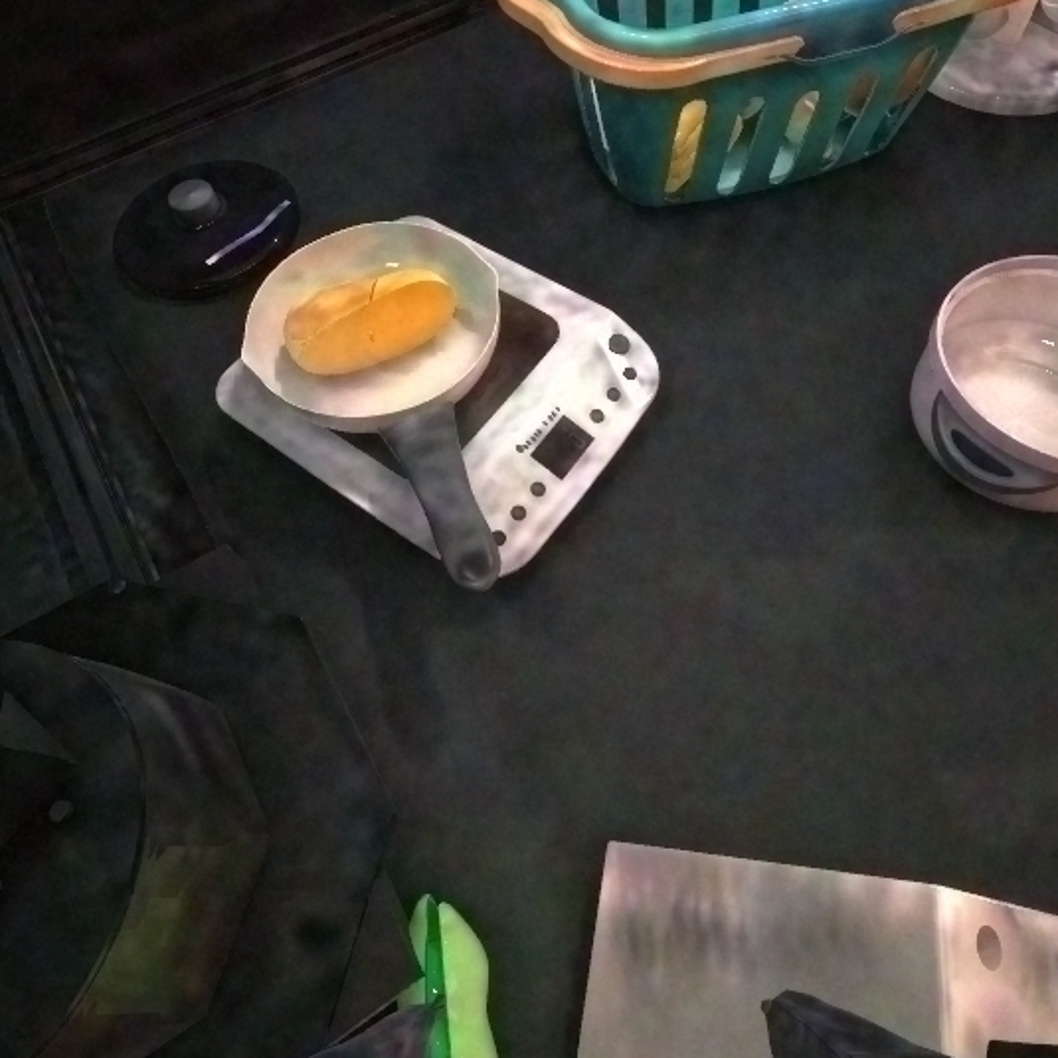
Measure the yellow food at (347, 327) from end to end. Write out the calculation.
True span ≈ 8.0 cm
Edges: (284, 343), (456, 300)
Span in pixels = √((456 − 284)² + (343 − 300)²) = 177 px
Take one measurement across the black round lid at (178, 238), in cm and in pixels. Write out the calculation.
True span ≈ 11.3 cm
Edges: (114, 260), (298, 199)
Span in pixels = √((298 − 114)² + (260 − 199)²) = 194 px
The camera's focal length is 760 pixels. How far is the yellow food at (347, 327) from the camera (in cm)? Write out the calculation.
Depth = focal length × true span / span in pixels = 760 × 8.0 / 177 = 34.4 cm
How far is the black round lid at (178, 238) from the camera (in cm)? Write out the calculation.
Depth = focal length × true span / span in pixels = 760 × 11.3 / 194 = 44.3 cm
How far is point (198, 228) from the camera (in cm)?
45.0
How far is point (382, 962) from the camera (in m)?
0.248
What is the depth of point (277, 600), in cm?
34.9
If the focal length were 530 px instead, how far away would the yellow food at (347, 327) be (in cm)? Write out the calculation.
Depth = focal length × true span / span in pixels = 530 × 8.0 / 177 = 24.0 cm
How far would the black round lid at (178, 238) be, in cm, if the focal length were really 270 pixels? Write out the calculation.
Depth = focal length × true span / span in pixels = 270 × 11.3 / 194 = 15.7 cm
